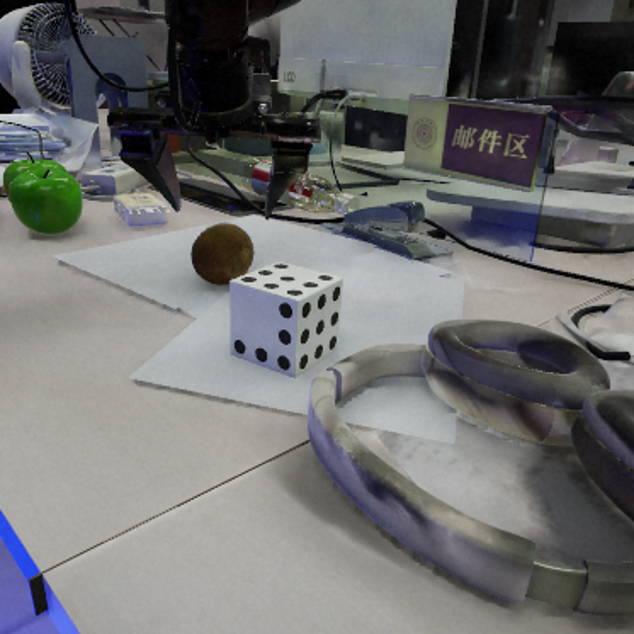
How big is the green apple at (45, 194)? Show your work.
True size ≈ 8.0 cm
Edge pixels: (45, 168), (45, 234)
Apparent size = 234 - 168 = 66 px
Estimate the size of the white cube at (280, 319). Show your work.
True size ≈ 8.0 cm
Edge pixels: (229, 316), (339, 324)
Apparent size = √((339 - 229)² + (324 - 316)²) = 110 px
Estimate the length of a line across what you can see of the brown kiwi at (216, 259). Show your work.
True size ≈ 6.0 cm
Edge pixels: (200, 276), (245, 231)
Apparent size = √((245 - 200)² + (276 - 231)²) = 64 px
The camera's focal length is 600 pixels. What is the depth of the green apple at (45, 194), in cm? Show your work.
Distance from the camera = focal length · true size / apparent size = 600 · 8.0 / 66 = 72.7 cm
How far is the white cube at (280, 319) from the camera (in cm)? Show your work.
Distance from the camera = focal length · true size / apparent size = 600 · 8.0 / 110 = 43.6 cm
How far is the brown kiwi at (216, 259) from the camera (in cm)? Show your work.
Distance from the camera = focal length · true size / apparent size = 600 · 6.0 / 64 = 56.2 cm
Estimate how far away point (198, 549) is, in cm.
26.7
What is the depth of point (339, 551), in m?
0.27
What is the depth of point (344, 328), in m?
0.49
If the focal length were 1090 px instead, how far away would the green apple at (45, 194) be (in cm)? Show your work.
Distance from the camera = focal length · true size / apparent size = 1090 · 8.0 / 66 = 132.1 cm
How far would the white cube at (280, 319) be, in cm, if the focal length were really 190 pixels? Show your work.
Distance from the camera = focal length · true size / apparent size = 190 · 8.0 / 110 = 13.8 cm
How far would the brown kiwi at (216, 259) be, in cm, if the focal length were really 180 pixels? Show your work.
Distance from the camera = focal length · true size / apparent size = 180 · 6.0 / 64 = 16.9 cm
